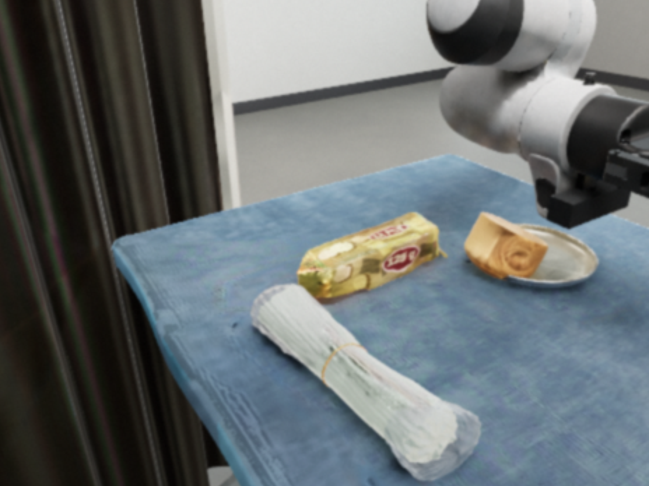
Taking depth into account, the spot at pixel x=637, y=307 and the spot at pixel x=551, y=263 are 0.103 meters apart.
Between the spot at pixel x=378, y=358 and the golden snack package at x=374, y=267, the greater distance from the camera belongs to the golden snack package at x=374, y=267.
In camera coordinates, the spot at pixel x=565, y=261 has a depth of 0.653 meters.
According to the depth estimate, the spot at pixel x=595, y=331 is 0.540 meters from the camera.
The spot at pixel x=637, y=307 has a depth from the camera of 0.573 meters.
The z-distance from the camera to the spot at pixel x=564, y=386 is 0.476 meters.
